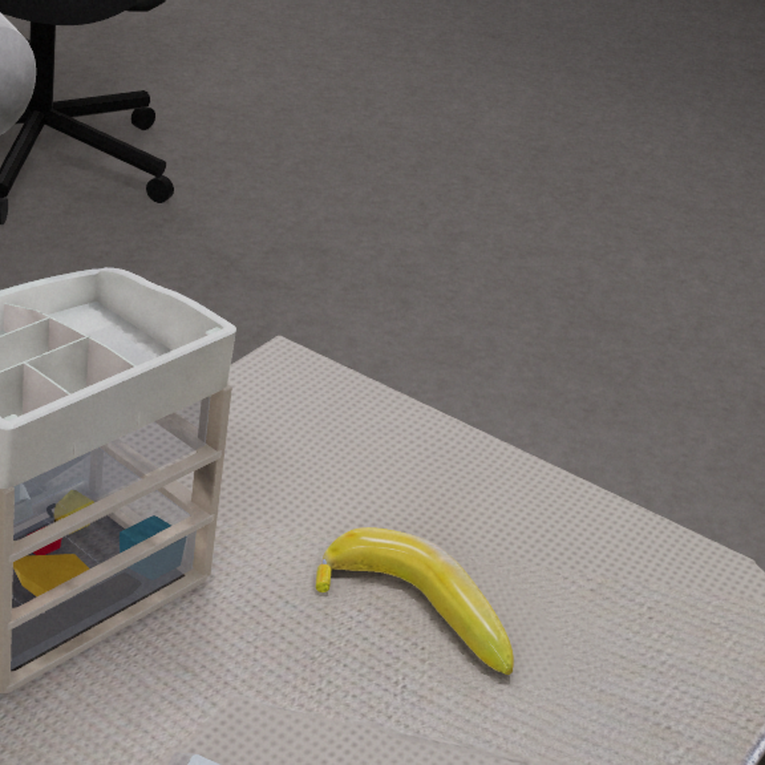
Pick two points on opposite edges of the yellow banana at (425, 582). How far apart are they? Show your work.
True size ≈ 15.7 cm
Edge pixels: (344, 532), (505, 632)
Size in the image = √((505 - 344)² + (632 - 532)²) = 190 px
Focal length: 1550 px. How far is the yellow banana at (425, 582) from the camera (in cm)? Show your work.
Distance from the camera = focal length · true size / size in the image = 1550 · 15.7 / 190 = 128.1 cm
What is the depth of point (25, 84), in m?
1.174
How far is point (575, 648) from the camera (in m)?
1.232
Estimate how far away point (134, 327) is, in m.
1.199
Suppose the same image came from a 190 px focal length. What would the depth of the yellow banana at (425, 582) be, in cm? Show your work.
Distance from the camera = focal length · true size / size in the image = 190 · 15.7 / 190 = 15.7 cm
